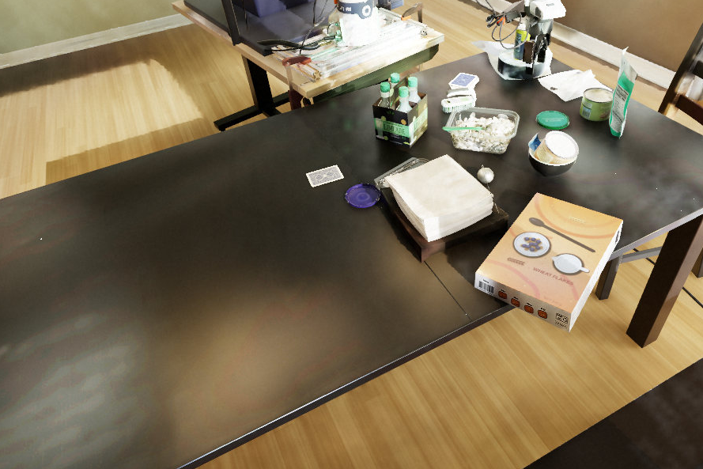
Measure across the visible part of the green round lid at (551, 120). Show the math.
True span: about 9.2 cm
Endpoints: (536, 120), (569, 120)
Span in pixels = 569 - 536 = 33 px
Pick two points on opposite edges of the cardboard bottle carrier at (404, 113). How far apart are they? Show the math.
True span: about 18.7 cm
Endpoints: (376, 138), (426, 95)
Span in pixels = sqrt((426 - 376)^2 + (138 - 95)^2) = 66 px
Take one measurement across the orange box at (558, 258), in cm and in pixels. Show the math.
True span: about 19.7 cm
Endpoints: (507, 231), (597, 279)
Span in pixels = sqrt((597 - 507)^2 + (279 - 231)^2) = 102 px
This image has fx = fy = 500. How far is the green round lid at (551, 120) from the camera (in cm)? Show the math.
Depth = focal length * true span / span in pixels = 500 * 9.2 / 33 = 139.4 cm
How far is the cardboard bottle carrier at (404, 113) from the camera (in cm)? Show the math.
Depth = focal length * true span / span in pixels = 500 * 18.7 / 66 = 141.7 cm
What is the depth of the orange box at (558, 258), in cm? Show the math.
Depth = focal length * true span / span in pixels = 500 * 19.7 / 102 = 96.6 cm
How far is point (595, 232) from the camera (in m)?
1.039
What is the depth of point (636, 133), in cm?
138.2
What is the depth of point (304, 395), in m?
0.872
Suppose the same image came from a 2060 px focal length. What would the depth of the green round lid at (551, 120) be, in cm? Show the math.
Depth = focal length * true span / span in pixels = 2060 * 9.2 / 33 = 574.3 cm
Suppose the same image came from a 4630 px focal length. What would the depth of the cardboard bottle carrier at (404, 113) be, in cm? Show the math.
Depth = focal length * true span / span in pixels = 4630 * 18.7 / 66 = 1311.8 cm
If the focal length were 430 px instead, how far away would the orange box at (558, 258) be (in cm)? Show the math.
Depth = focal length * true span / span in pixels = 430 * 19.7 / 102 = 83.0 cm
